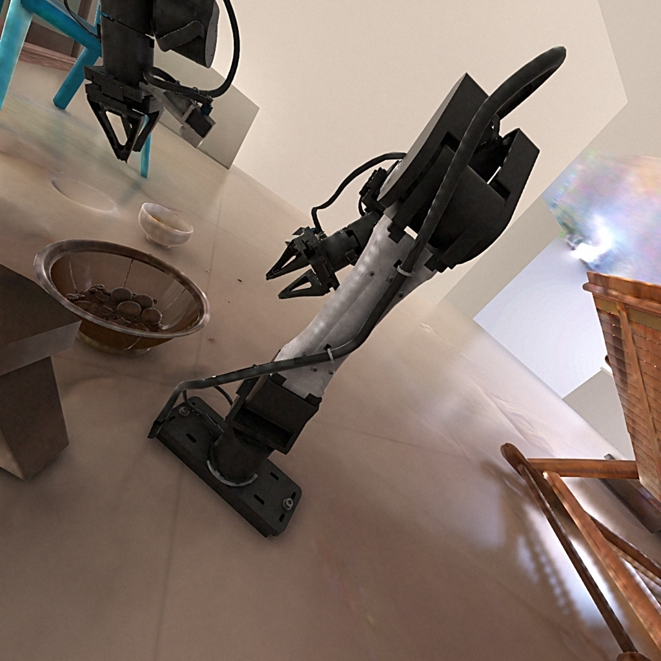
camera-nearest of the wooden recliner at (626, 355) and the large brown bowl at (146, 278): the large brown bowl
pixel (88, 385) z-depth: 13.9 inches
pixel (183, 43) distance from the wooden recliner at (626, 355): 42.8 inches
less depth (pixel (66, 181) vs pixel (451, 165)): pixel (451, 165)
farther of pixel (183, 43) and the white bowl at (161, 235): the white bowl at (161, 235)
pixel (208, 519) depth: 12.7 inches
point-to-point distance the white bowl at (161, 235)–the large brown bowl at (146, 278): 9.4 inches
3D distance between pixel (208, 519) and pixel (66, 181): 31.6 inches
